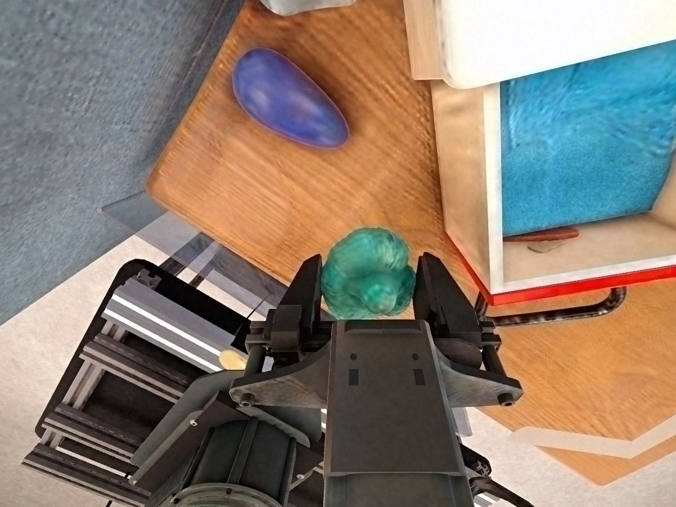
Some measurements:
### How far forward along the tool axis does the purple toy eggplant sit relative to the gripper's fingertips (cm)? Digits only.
6.2

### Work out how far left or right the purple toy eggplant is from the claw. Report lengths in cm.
left by 4.4

